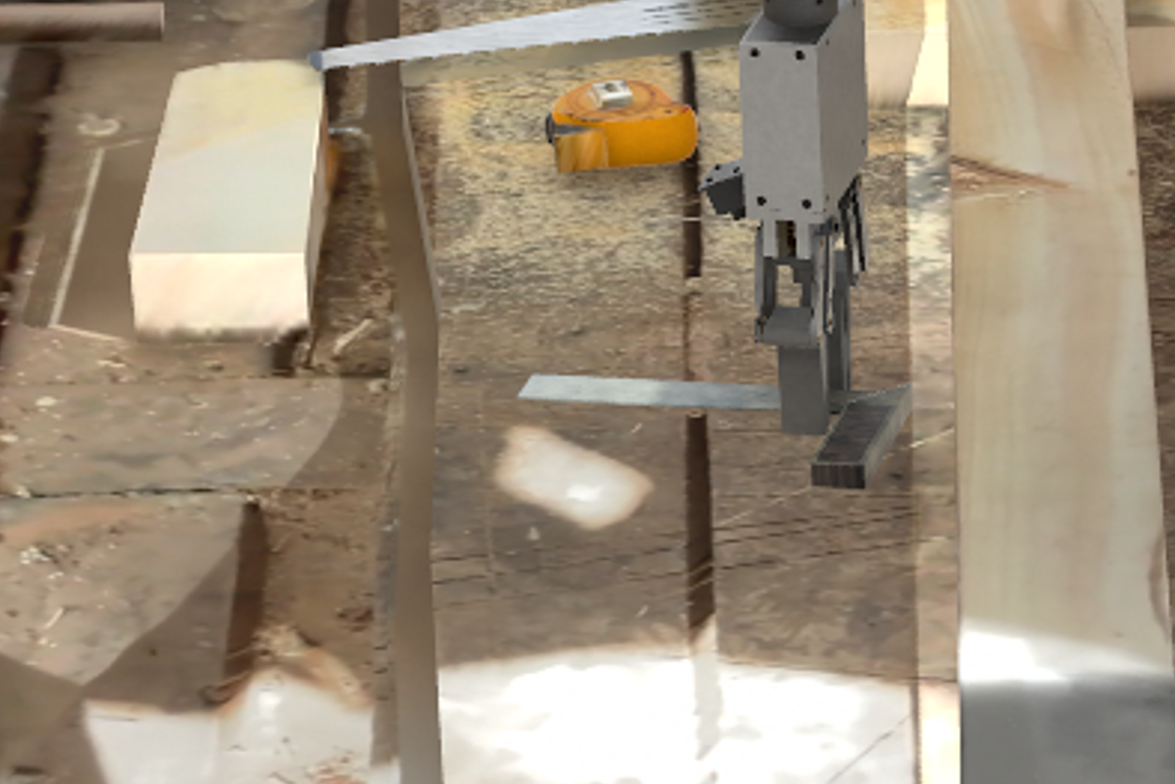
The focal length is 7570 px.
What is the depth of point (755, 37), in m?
3.694
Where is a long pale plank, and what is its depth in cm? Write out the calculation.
Location: (1033, 126)
Edge pixels: (954, 377), (1153, 373)
Size in the image = √((1153 − 954)² + (377 − 373)²) = 199 px
True size ≈ 9.9 cm
Depth = focal length × true size ÷ size in the image = 7570 × 9.9 ÷ 199 = 376.6 cm
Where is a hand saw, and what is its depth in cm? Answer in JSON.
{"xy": [657, 13], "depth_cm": 438.4}
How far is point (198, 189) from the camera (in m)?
4.165
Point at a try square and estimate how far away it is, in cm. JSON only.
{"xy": [857, 466], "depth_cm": 372.1}
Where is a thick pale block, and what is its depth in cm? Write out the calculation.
Location: (207, 278)
Edge pixels: (146, 193), (321, 211)
Size in the image = √((321 − 146)² + (211 − 193)²) = 176 px
True size ≈ 9.9 cm
Depth = focal length × true size ÷ size in the image = 7570 × 9.9 ÷ 176 = 425.8 cm
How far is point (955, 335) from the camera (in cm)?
380.6
